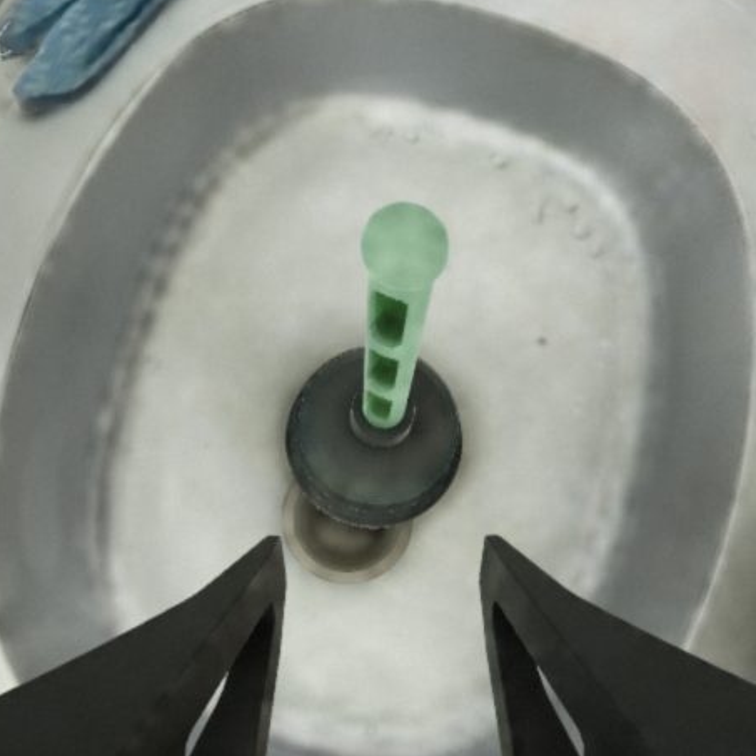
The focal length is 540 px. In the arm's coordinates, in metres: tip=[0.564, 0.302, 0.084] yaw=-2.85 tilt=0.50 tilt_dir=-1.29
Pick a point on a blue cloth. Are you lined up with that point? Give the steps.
Blue cloth: at (102, 12)
Going straight down, the gripper lands at: (379, 493)
Error right in the image ≈ -0.135 m
Error up in the image ≈ 0.221 m
Image right, in the arm's axes = (cos(yaw), sin(yaw)) = (cos(-2.85), sin(-2.85)) = (-0.958, -0.287)
Image up, in the arm's axes = (-sin(yaw), cos(yaw)) = (0.287, -0.958)
Move = error right * image right + error up * image up = -0.135 * (-0.958, -0.287) + 0.221 * (0.287, -0.958) = (0.193, -0.173) m
New position = tip + move = (0.564, 0.302) + (0.193, -0.173) = (0.757, 0.129) m
Length of the move = sqrt(0.193^2 + (-0.173)^2) = 0.259 m
Lined up (within 0.02 m)? 0.259 >= 0.02, so no
